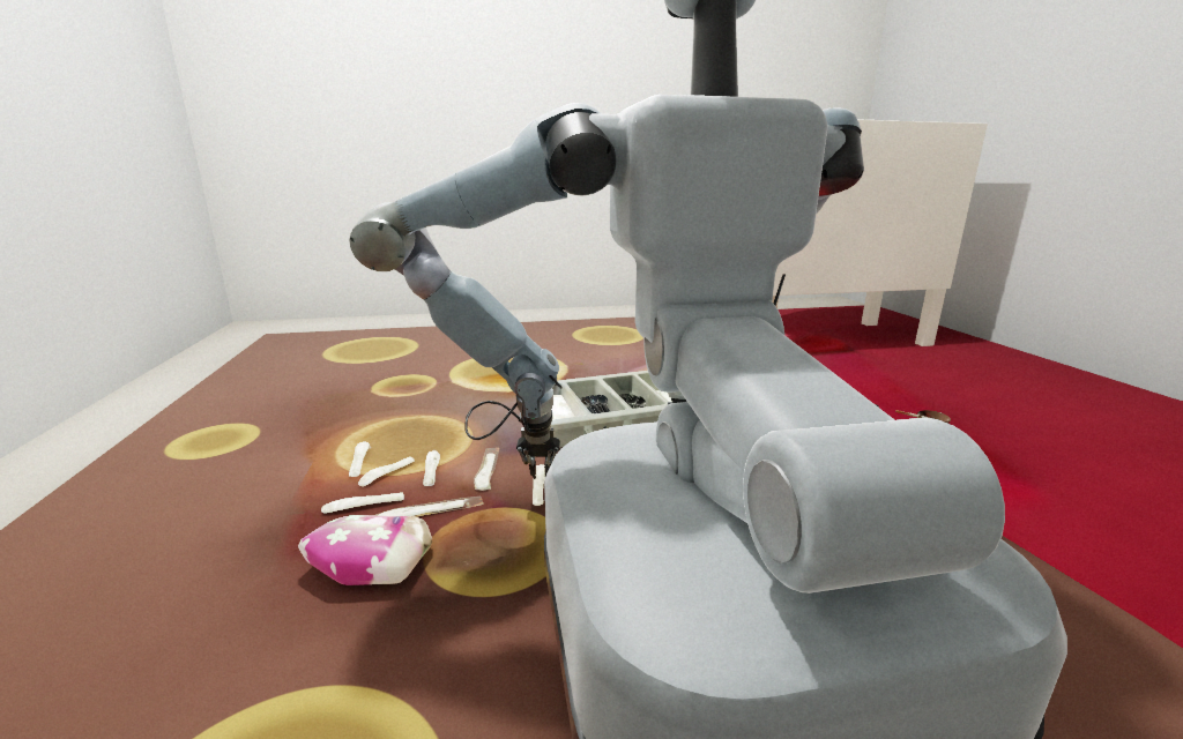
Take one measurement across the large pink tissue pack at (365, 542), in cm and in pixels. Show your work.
Actual size ≈ 12.9 cm
Opposite edges: (365, 514), (365, 583)
Apparent size = 583 - 514 = 69 px
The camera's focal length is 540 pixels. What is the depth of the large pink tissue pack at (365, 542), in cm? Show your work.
Depth = focal length * actual size / apparent size = 540 * 12.9 / 69 = 101.0 cm
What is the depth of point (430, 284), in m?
0.903
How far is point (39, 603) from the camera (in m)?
0.922
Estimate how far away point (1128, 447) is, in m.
1.469
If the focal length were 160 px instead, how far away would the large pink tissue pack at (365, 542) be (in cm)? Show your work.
Depth = focal length * actual size / apparent size = 160 * 12.9 / 69 = 29.9 cm
